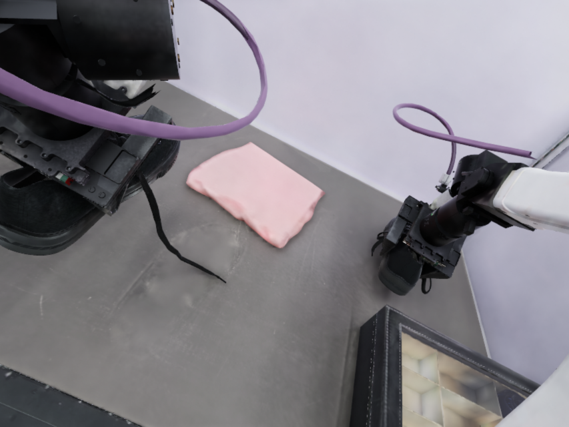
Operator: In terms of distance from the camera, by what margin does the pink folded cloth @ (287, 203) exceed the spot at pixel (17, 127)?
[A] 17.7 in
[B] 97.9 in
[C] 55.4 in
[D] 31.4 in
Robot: A
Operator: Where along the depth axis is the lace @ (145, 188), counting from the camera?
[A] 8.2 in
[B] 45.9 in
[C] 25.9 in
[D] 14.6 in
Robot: D
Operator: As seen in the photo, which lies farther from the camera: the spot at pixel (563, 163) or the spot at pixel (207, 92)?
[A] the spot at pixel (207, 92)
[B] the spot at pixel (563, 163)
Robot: A
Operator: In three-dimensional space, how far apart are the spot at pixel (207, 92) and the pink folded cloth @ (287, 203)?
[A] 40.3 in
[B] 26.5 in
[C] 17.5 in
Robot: C
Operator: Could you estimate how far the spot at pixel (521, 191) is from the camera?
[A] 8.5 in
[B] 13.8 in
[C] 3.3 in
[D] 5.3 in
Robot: B
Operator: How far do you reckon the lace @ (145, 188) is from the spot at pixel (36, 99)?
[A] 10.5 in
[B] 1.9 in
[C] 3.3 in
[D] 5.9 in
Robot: A
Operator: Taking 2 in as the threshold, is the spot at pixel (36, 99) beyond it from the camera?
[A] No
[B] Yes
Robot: B
